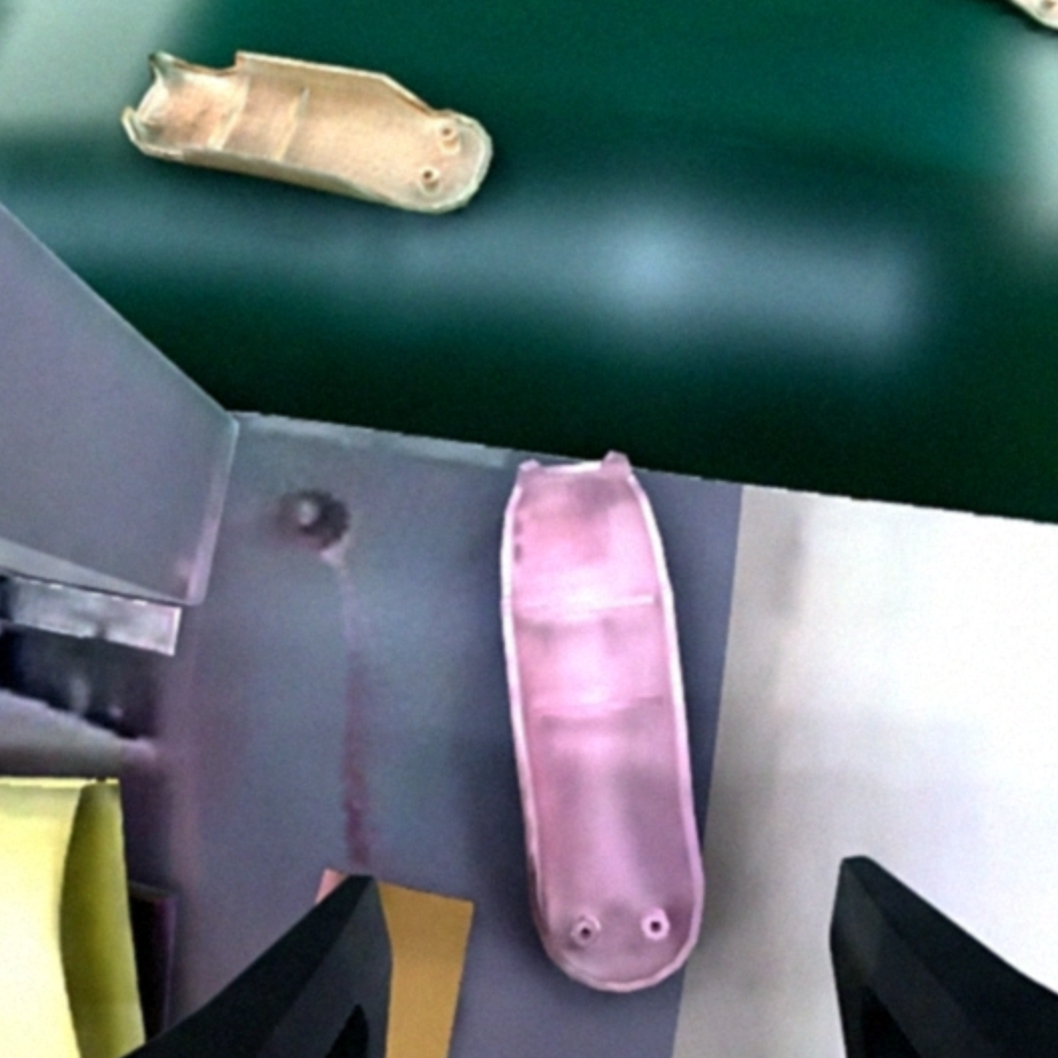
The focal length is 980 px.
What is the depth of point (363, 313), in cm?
20.6
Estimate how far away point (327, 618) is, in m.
0.177
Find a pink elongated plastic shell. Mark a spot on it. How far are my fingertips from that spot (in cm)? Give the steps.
Where the fingertips would meet: at (610, 911), depth: about 10.3 cm
Pink elongated plastic shell: at (606, 712), depth: about 17.0 cm
Forward = object depth - fingertip depth = 17.0 - 10.3 = 6.7 cm
Right of the fingertips: about 0.1 cm
Down from the fingertips: about -0.8 cm
Total distance = sqrt(forward^2 + right^2 + down^2) = sqrt(6.7^2 + 0.1^2 + (-0.8)^2) = 6.7 cm
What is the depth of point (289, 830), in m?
0.168
